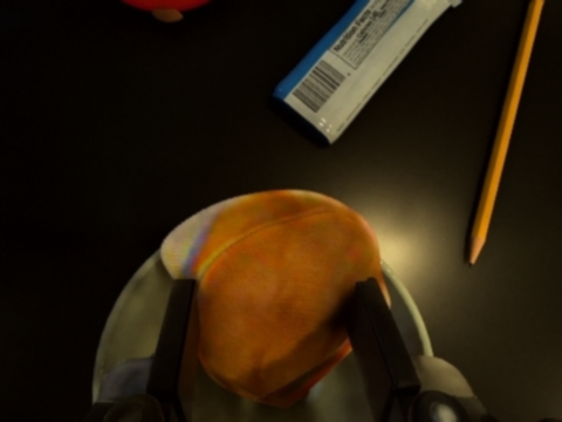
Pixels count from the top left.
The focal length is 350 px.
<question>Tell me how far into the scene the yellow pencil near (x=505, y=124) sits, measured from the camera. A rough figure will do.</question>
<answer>21 centimeters from the camera.</answer>
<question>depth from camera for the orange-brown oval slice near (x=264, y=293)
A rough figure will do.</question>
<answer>About 11 centimeters.</answer>
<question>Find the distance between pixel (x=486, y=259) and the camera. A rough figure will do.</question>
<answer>20 centimeters or so.</answer>
